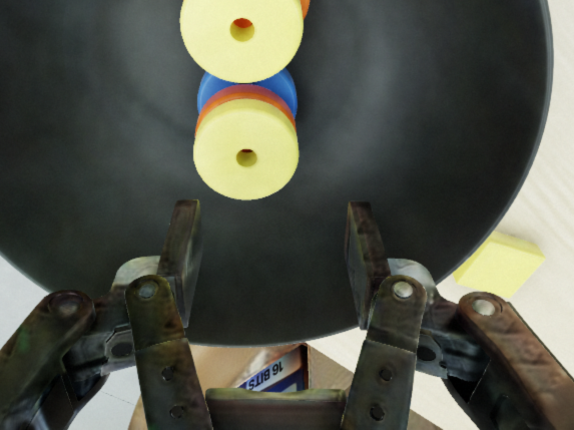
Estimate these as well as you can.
### The yellow ring at 229,2 closer than 17 centimeters to the fingertips? Reply YES or NO.
YES

### How far must the jaws travel forward to reach the level of point 70,154 in centimeters?
2.8

### Sighting down the gripper, is point 70,154 within 4 centimeters of that line? Reply YES or NO.
NO

### Along the approach direction, how far must the gripper still advance to reach point 343,130 in centimeters?
4.8

### To center the gripper on point 343,130, go left or right?
right

